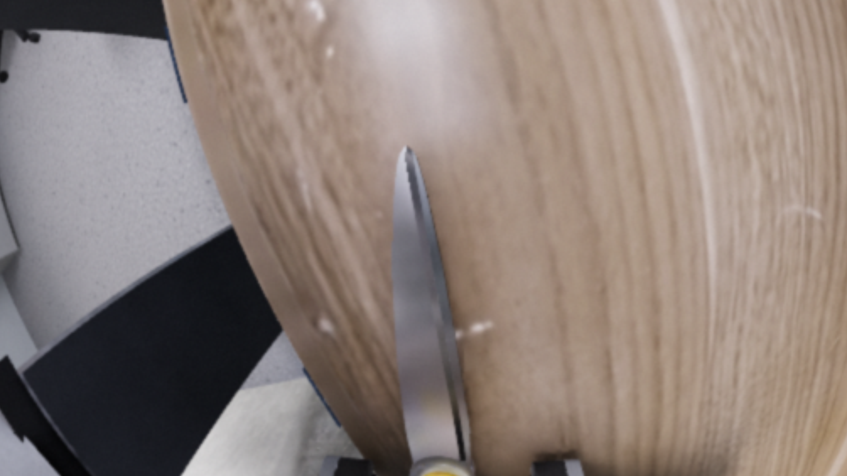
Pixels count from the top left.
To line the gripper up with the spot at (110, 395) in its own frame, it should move 25.1 cm to the left and 5.1 cm down.
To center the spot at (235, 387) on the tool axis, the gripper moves 22.6 cm to the left and 12.9 cm down.
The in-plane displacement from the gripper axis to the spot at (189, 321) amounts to 25.0 cm to the left and 5.3 cm down.
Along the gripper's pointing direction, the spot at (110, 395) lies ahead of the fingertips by 5.7 cm.
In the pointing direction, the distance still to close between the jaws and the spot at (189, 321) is 17.3 cm.
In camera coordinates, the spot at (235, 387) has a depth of 32.8 cm.
